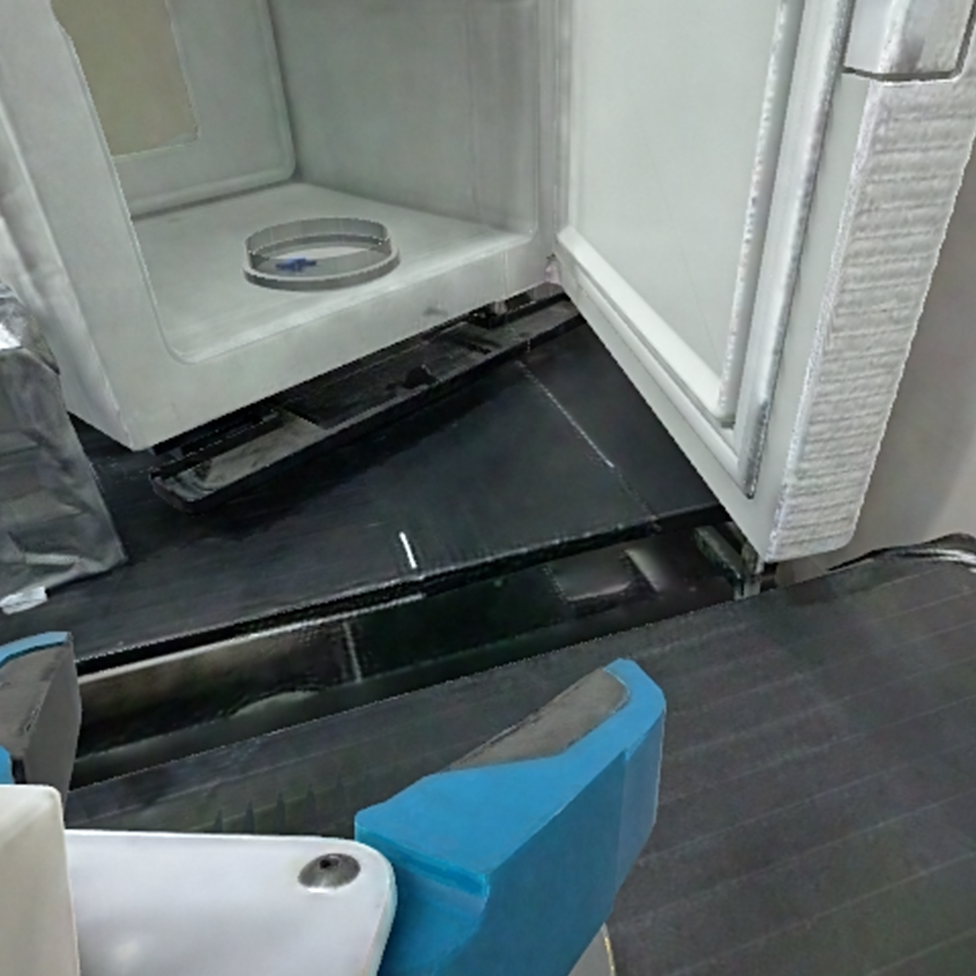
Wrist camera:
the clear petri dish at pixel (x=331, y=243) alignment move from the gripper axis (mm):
left 122 / up 125
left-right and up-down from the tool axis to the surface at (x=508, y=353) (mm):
left 2 / up 58
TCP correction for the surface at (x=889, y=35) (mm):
right 129 / up 154
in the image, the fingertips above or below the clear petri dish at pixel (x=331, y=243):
below
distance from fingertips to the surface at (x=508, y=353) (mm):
336
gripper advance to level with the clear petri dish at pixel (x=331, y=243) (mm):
354
